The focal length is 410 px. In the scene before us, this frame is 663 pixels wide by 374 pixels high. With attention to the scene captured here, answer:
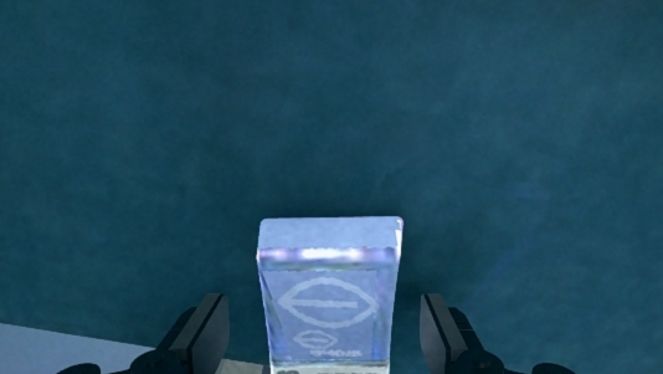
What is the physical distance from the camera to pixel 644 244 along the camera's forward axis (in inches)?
6.33

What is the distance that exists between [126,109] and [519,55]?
129 millimetres

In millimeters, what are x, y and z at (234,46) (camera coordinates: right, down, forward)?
(-30, -43, 126)

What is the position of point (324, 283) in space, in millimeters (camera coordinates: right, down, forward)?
(-2, 34, 145)

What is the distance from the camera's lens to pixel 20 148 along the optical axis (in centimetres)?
14.8

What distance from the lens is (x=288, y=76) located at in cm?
13.1

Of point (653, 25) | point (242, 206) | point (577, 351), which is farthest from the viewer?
point (577, 351)

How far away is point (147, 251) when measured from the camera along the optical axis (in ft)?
0.56

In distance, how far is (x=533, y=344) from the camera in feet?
0.64

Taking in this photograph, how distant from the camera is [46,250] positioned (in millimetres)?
173

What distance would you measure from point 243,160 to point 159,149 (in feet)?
0.10

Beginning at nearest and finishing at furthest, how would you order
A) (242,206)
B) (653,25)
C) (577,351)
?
(653,25), (242,206), (577,351)

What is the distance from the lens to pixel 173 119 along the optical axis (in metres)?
0.14

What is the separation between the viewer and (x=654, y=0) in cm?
11.5

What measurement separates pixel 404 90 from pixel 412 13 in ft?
0.08

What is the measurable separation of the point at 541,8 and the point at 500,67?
0.02 meters

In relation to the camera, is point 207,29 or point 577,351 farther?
point 577,351

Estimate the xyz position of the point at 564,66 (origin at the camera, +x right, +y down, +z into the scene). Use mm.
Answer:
(73, -38, 125)

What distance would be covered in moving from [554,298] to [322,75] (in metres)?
0.14

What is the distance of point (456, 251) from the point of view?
0.17 meters

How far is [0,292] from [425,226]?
0.19 meters

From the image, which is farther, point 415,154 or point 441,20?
point 415,154

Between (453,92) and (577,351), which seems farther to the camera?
(577,351)
